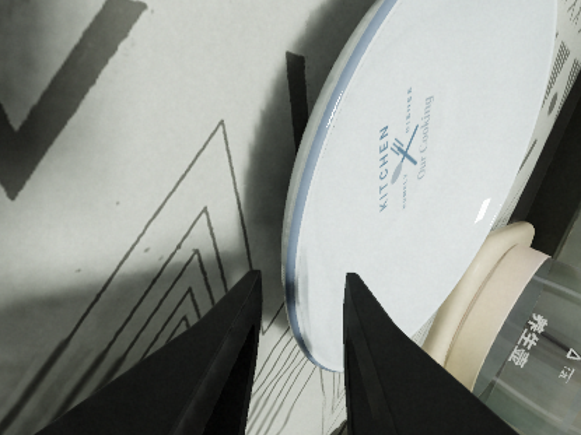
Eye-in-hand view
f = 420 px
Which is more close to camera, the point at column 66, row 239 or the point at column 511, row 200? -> The point at column 66, row 239
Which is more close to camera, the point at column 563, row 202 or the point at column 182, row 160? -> The point at column 182, row 160
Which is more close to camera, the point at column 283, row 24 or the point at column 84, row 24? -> The point at column 84, row 24
